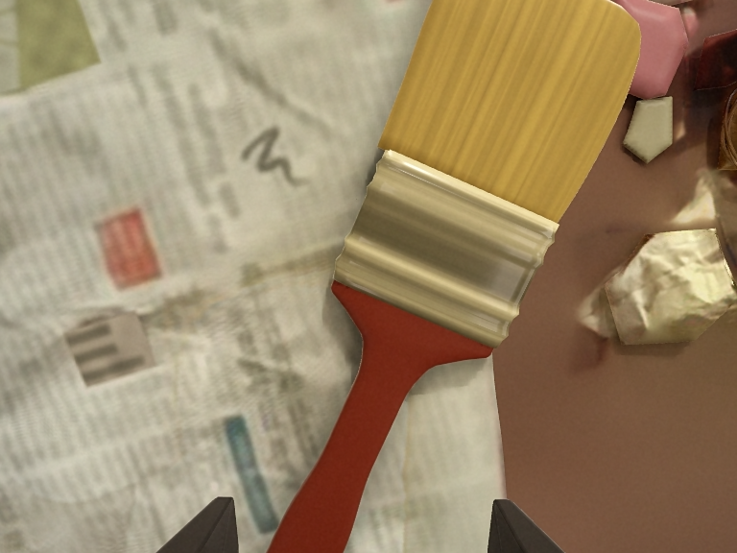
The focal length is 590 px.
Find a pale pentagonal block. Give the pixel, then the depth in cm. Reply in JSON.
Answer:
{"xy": [653, 119], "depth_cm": 87.8}

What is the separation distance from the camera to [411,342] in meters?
0.17

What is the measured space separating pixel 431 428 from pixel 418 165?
8.5 centimetres

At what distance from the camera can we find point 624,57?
157mm

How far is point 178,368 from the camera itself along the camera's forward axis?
0.19m

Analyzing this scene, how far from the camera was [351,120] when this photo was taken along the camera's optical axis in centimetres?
17.4

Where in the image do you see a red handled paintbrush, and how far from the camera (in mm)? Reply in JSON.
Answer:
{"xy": [533, 106], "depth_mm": 158}

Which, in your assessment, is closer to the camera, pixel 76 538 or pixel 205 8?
pixel 205 8

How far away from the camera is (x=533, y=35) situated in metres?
0.15

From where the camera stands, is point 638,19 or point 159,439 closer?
point 159,439

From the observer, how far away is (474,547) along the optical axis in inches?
7.68

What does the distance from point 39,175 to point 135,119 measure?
34 mm

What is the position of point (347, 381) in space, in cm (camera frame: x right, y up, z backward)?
(-0.7, -3.4, -18.7)

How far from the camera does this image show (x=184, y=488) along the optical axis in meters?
0.19

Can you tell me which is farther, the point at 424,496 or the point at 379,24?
the point at 424,496

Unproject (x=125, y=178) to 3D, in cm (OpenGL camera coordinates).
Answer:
(-7.4, 3.0, -17.7)

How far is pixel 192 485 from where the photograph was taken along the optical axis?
0.19 metres

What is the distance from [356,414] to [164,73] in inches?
4.57

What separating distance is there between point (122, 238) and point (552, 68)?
0.440ft
